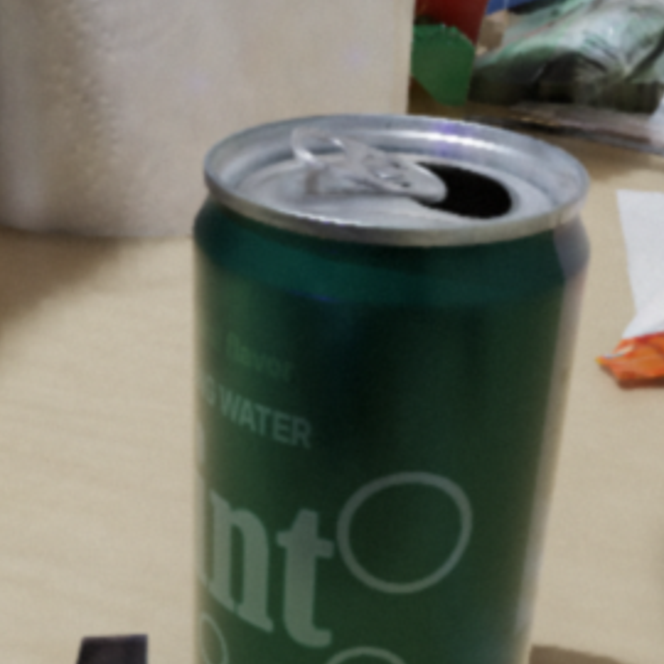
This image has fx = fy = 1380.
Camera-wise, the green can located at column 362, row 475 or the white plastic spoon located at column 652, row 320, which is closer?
The green can.
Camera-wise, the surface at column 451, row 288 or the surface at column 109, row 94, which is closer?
The surface at column 451, row 288.
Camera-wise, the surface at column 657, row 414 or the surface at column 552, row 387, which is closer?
The surface at column 552, row 387.
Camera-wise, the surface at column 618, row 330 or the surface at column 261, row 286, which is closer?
The surface at column 261, row 286.
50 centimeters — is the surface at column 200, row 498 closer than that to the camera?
Yes.
